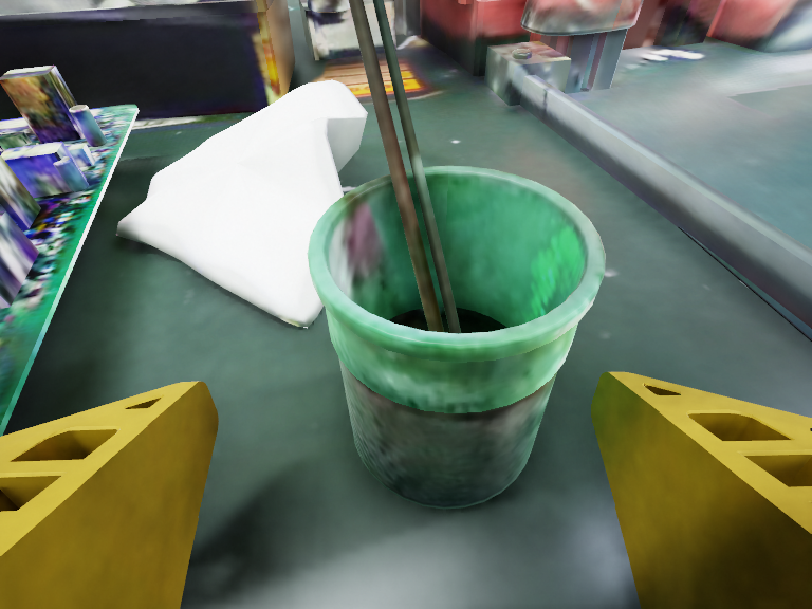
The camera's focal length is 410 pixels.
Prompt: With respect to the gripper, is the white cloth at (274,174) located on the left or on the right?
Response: Left

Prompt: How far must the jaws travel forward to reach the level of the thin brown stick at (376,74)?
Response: Approximately 35 mm

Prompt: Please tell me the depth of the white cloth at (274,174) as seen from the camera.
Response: Approximately 196 mm

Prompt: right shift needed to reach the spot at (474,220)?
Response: Yes

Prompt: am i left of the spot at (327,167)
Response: No

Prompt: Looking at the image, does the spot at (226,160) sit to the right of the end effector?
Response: No

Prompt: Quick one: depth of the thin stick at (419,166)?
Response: Approximately 94 mm

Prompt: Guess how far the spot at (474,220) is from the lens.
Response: Approximately 108 mm

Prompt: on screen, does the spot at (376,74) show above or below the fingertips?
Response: Above

